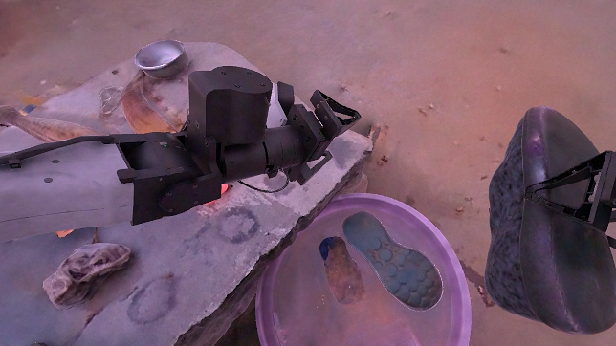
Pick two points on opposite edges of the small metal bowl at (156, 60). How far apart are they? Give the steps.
Actual size: about 13.1 cm
Edges: (142, 70), (184, 49)
Apparent size = sqrt((184 - 142)^2 + (70 - 49)^2) = 47 px
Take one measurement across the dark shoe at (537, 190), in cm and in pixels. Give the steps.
Actual size: about 24.8 cm
Edges: (525, 112), (559, 331)
Apparent size = sqrt((559 - 525)^2 + (331 - 112)^2) = 222 px
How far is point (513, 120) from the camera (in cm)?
101.9
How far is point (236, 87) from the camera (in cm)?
23.1
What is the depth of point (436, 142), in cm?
98.1
